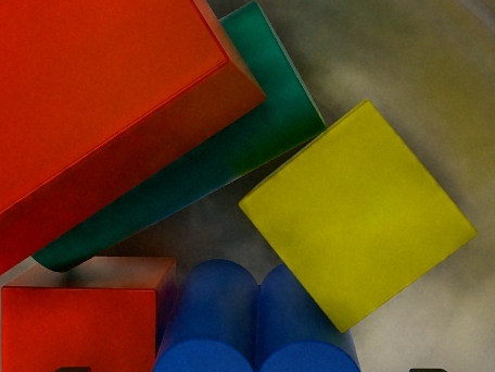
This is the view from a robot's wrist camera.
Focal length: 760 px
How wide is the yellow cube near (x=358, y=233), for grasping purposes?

2.9 centimetres.

